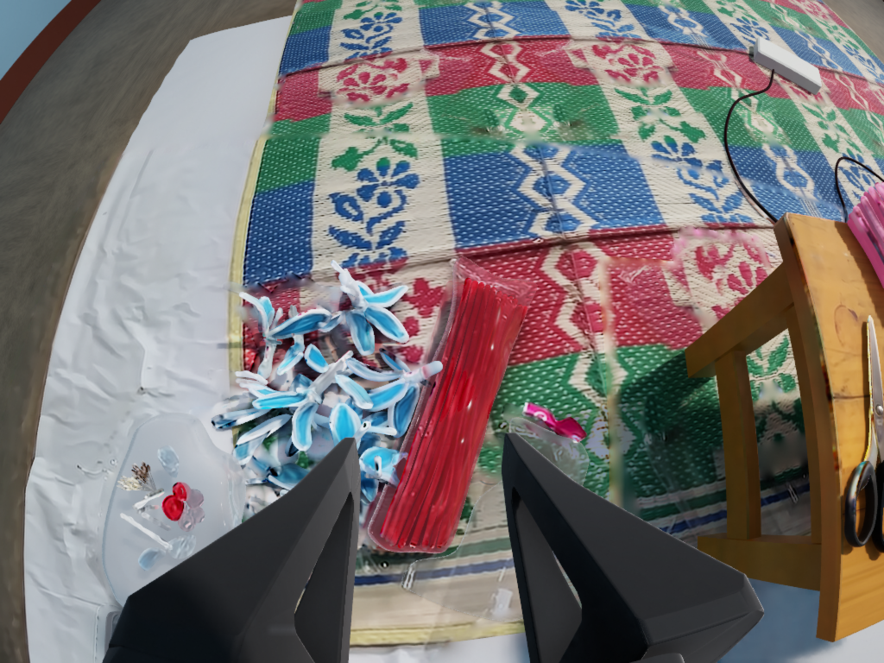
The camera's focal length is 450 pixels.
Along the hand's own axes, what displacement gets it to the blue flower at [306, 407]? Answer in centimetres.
left: 13.1 centimetres; down: 20.2 centimetres; forward: 29.5 centimetres

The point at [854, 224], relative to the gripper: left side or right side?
right

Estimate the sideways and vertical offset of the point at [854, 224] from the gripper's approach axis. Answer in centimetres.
right: 34.0 centimetres; up: 4.8 centimetres

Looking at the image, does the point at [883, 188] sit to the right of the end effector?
yep

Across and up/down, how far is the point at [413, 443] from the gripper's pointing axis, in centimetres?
left: 1.5 centimetres; down: 22.0 centimetres

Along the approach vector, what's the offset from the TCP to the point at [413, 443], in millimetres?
approximately 256 millimetres

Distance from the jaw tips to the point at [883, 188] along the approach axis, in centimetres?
approximately 13.5 centimetres

